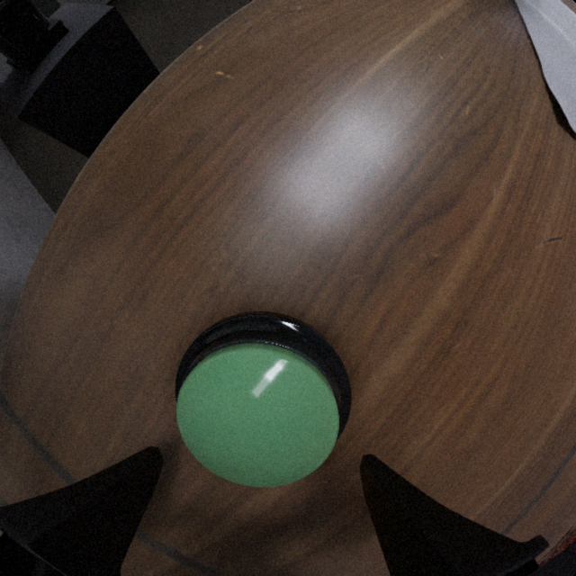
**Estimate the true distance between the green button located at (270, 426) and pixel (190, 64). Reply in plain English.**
Pixel (190, 64) lies at a distance from the green button located at (270, 426) of about 0.20 m.

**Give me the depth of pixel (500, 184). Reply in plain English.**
The distance between the lens and pixel (500, 184) is 0.13 m.

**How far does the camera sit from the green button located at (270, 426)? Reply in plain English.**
The depth of the green button located at (270, 426) is 0.09 m.

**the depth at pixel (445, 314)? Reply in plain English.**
The depth of pixel (445, 314) is 0.13 m.

